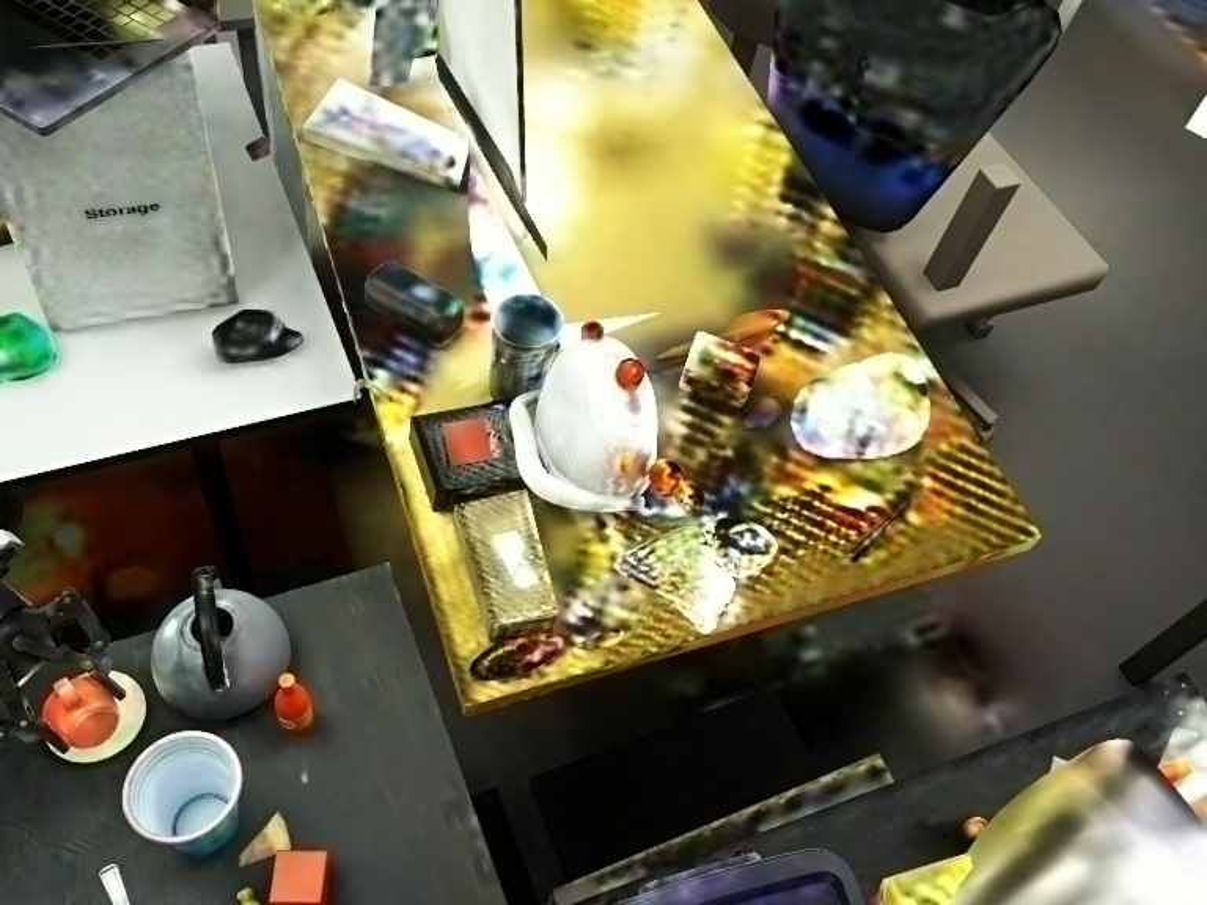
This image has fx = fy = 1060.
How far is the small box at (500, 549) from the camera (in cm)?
123.3
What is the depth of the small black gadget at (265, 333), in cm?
148.9
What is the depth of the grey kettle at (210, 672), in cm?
102.9
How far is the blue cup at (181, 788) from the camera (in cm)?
95.4
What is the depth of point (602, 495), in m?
1.203
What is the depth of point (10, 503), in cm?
178.5
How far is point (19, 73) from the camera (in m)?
1.113
